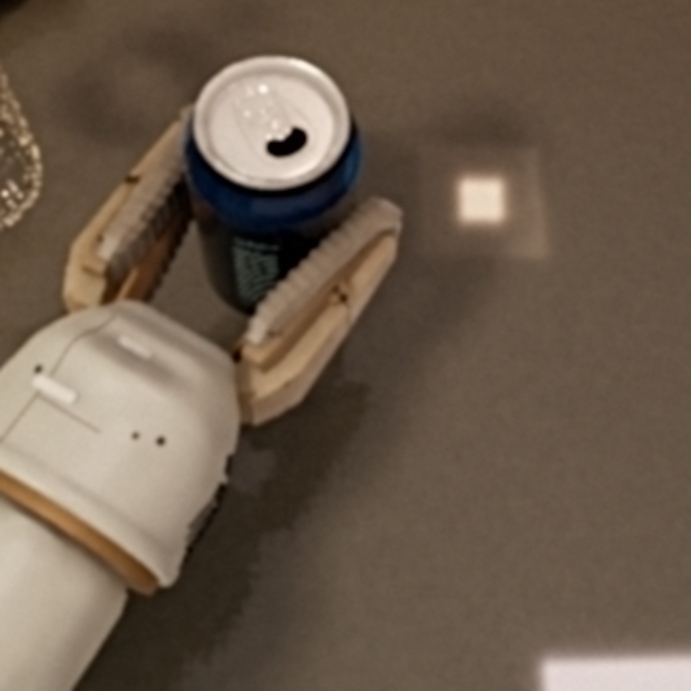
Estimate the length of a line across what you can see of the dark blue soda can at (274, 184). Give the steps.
Physical span ≈ 6.4 cm
Endpoints: (190, 200), (360, 168)
Span in the image = √((360 − 190)² + (200 − 168)²) = 173 px
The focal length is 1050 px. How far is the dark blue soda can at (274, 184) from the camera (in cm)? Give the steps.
Distance from the camera = focal length × physical span / span in the image = 1050 × 6.4 / 173 = 38.8 cm
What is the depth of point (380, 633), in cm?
45.7
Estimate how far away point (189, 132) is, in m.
0.38
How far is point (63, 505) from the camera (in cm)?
31.8
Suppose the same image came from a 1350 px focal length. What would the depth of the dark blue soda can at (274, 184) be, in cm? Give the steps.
Distance from the camera = focal length × physical span / span in the image = 1350 × 6.4 / 173 = 49.9 cm
